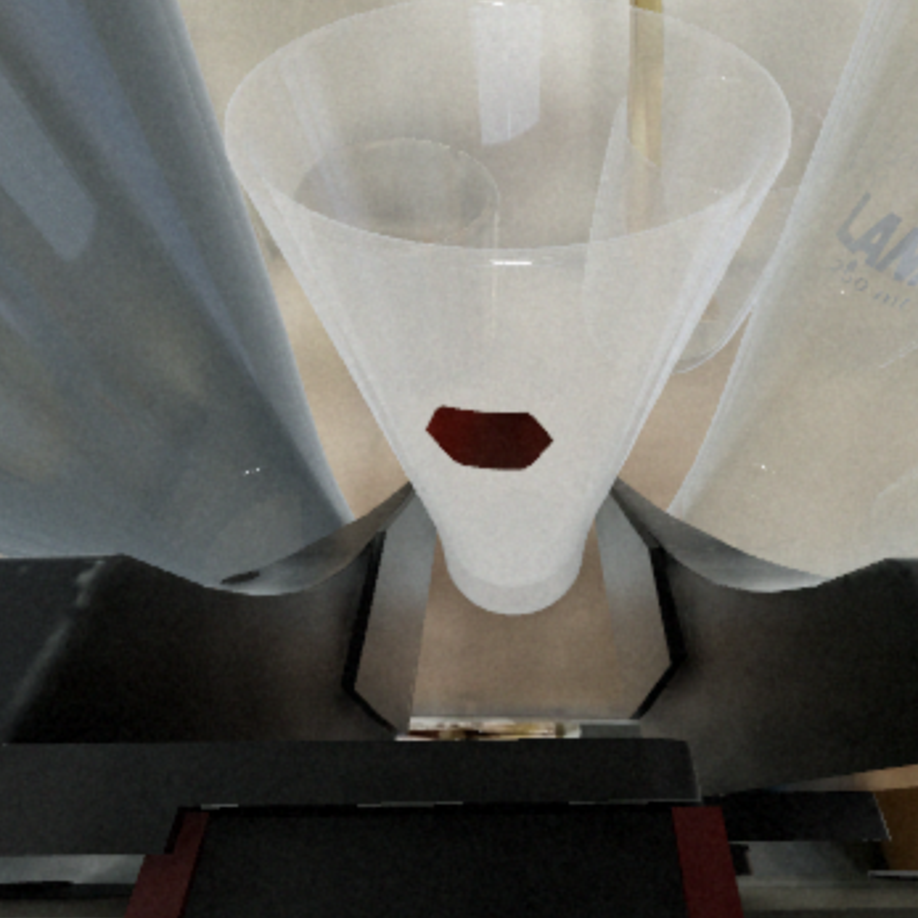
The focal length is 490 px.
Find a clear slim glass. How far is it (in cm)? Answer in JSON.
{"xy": [443, 181], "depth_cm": 8.9}
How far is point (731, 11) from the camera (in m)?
0.176
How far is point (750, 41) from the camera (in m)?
0.183
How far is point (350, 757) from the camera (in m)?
0.028
